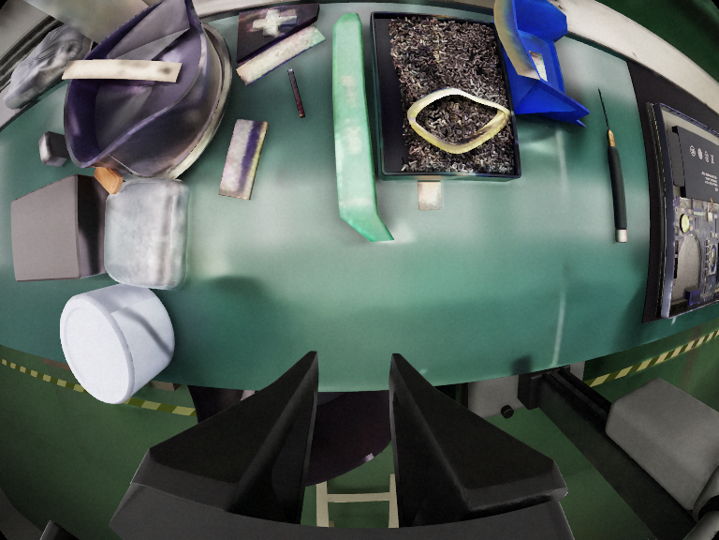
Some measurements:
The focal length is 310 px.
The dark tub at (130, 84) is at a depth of 17 cm.
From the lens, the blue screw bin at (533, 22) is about 18 cm away.
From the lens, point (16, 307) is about 23 cm away.
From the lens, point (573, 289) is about 23 cm away.
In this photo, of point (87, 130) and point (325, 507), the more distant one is point (325, 507).
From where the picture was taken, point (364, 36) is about 20 cm away.
